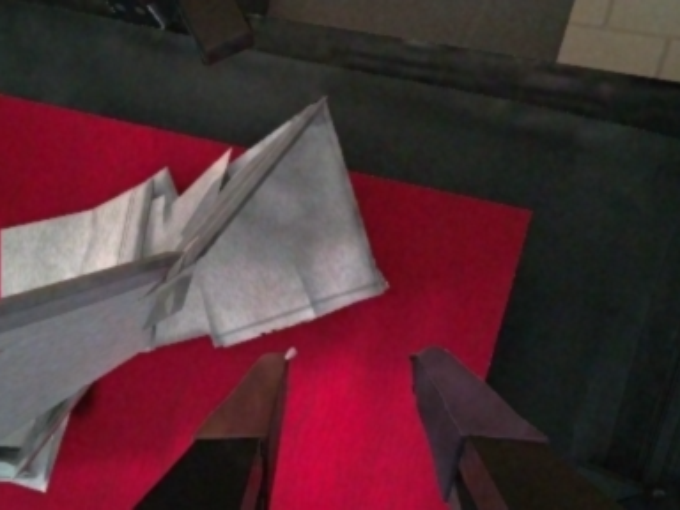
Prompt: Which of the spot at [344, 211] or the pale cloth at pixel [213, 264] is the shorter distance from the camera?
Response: spot at [344, 211]

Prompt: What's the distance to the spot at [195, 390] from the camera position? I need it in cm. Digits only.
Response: 31.7

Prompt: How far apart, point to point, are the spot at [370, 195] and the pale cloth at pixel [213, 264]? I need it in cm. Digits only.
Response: 9.4

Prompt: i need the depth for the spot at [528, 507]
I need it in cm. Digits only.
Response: 7.4

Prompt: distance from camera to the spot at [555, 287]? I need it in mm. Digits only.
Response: 341

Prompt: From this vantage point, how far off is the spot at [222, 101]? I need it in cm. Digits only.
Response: 40.2

